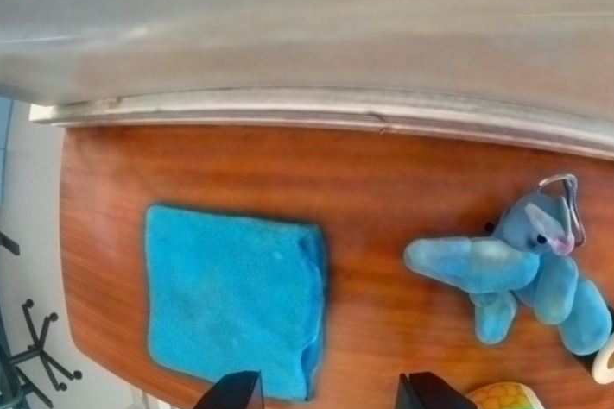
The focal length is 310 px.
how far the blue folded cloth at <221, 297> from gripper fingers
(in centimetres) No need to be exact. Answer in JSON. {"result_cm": 8}
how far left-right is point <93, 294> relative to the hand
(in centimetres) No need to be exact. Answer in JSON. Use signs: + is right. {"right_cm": -18}
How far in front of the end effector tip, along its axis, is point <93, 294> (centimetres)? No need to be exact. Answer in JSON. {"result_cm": 9}
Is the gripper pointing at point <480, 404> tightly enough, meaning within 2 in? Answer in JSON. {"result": false}
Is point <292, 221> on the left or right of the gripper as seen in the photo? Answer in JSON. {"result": "left"}
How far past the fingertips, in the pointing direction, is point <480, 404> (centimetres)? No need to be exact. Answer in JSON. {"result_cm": 2}
